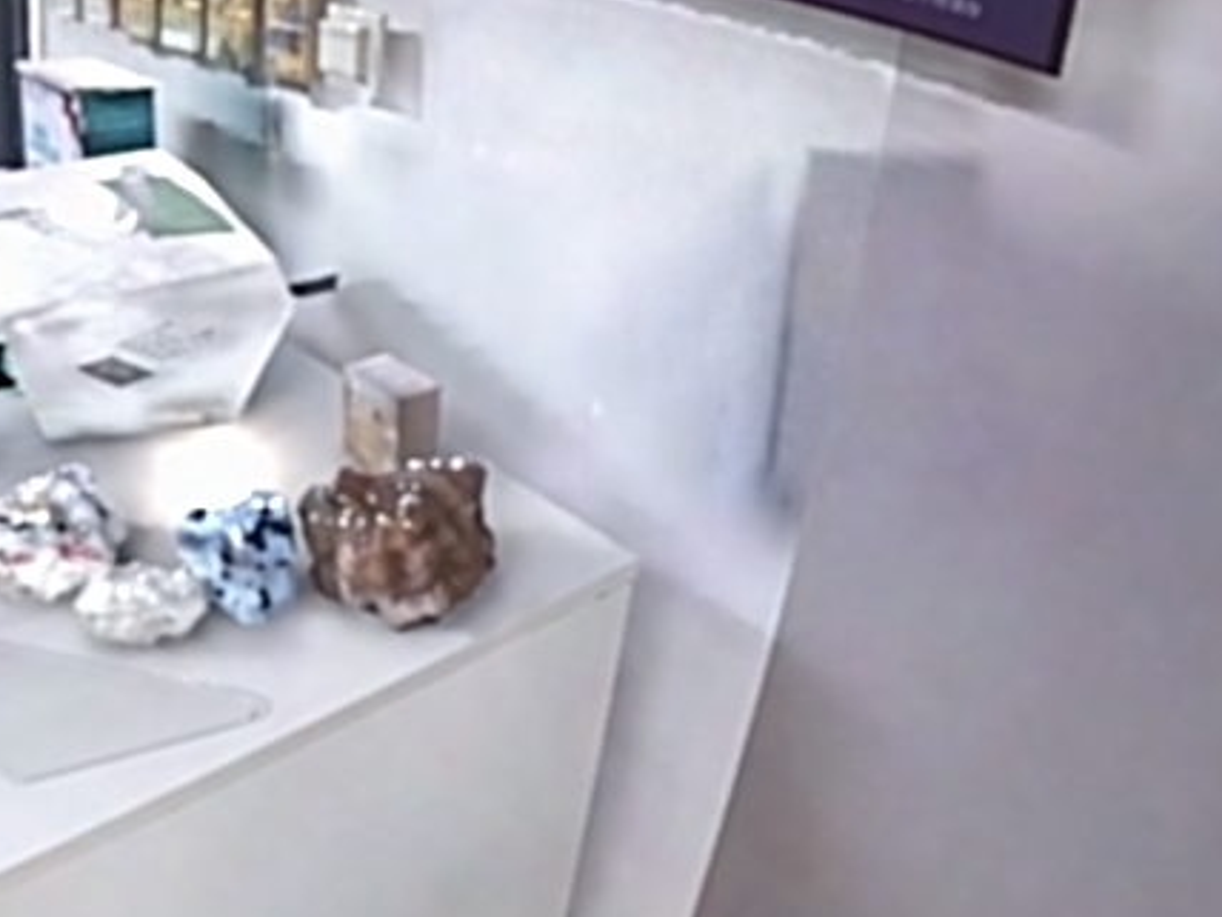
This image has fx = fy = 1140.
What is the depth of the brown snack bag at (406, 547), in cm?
83.1
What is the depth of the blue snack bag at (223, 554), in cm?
78.6
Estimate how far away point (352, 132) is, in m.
1.216
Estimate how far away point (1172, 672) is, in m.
0.723
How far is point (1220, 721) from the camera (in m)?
0.701
